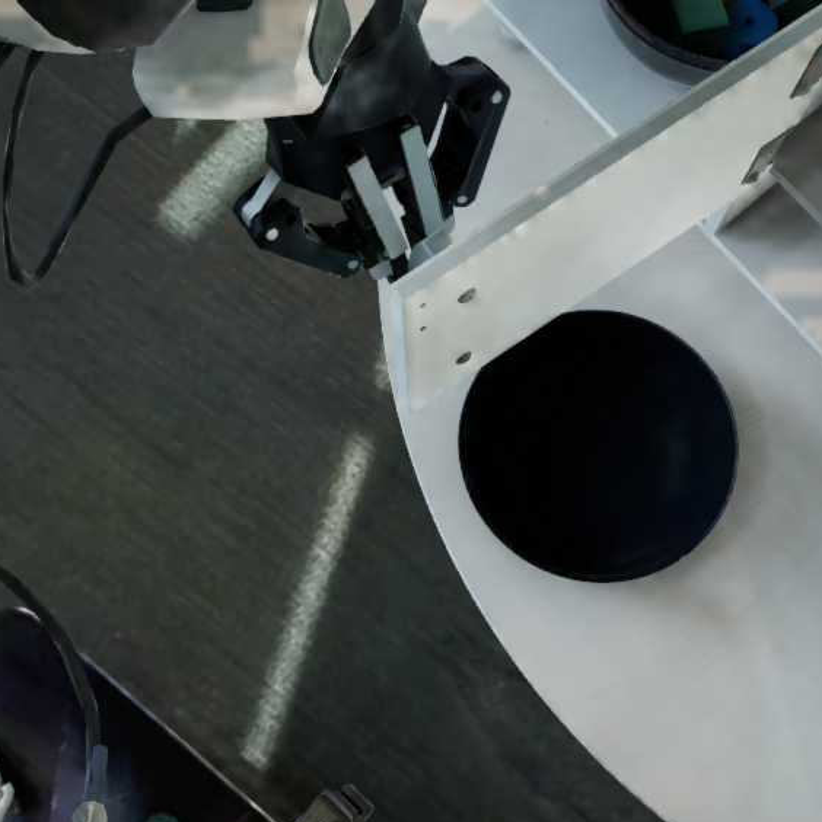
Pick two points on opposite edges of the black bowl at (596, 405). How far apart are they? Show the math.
Physical span: about 17.2 cm
Edge pixels: (486, 526), (715, 373)
Apparent span = sqrt((715 - 486)^2 + (526 - 373)^2) = 275 px
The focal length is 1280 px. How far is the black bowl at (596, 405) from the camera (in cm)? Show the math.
Depth = focal length * physical span / apparent span = 1280 * 17.2 / 275 = 80.1 cm
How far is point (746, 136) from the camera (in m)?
0.605
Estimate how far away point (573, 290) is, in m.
0.662
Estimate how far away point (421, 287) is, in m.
0.504
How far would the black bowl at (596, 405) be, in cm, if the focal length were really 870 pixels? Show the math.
Depth = focal length * physical span / apparent span = 870 * 17.2 / 275 = 54.4 cm
